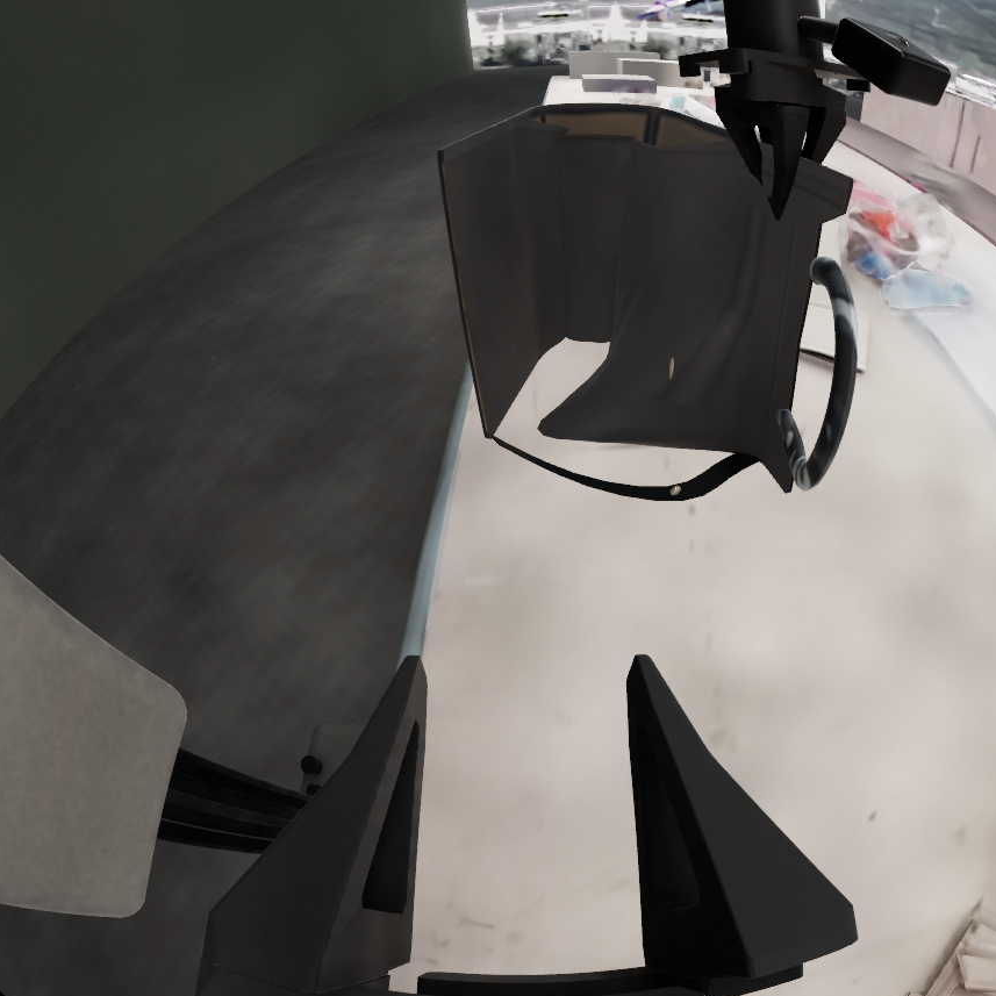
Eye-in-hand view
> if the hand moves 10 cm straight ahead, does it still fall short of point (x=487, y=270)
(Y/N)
Y
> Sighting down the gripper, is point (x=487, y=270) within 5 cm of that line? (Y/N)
Y
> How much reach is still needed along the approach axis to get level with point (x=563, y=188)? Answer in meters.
approximately 0.374 m
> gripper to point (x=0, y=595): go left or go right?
left
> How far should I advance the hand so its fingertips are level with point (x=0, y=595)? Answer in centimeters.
approximately 0.9 cm
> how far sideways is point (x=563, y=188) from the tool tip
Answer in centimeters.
right 3.4 cm
